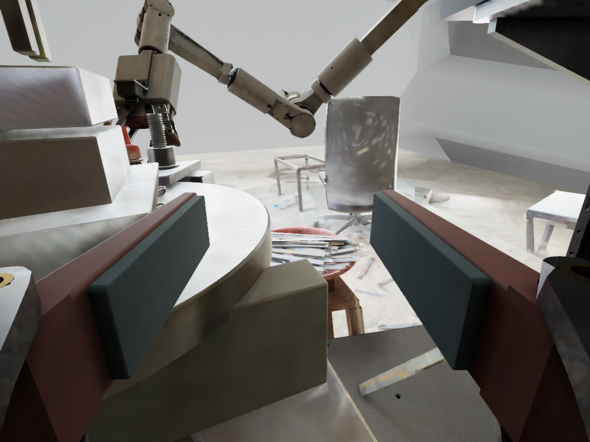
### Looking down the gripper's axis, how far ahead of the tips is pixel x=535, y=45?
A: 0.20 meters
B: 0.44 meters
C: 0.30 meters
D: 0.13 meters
C: 0.30 meters

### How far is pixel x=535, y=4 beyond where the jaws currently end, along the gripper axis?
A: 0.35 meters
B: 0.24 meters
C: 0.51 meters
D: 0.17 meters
B: 0.24 meters

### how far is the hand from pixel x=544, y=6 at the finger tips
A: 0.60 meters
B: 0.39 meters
B: 0.39 meters

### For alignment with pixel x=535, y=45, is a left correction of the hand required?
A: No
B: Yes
A: No

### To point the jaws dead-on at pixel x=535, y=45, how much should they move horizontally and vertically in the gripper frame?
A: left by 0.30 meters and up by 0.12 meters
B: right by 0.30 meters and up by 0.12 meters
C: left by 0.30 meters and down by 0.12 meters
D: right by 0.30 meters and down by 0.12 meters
B: right by 0.30 meters and up by 0.12 meters

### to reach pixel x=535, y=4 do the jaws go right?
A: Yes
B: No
A: Yes

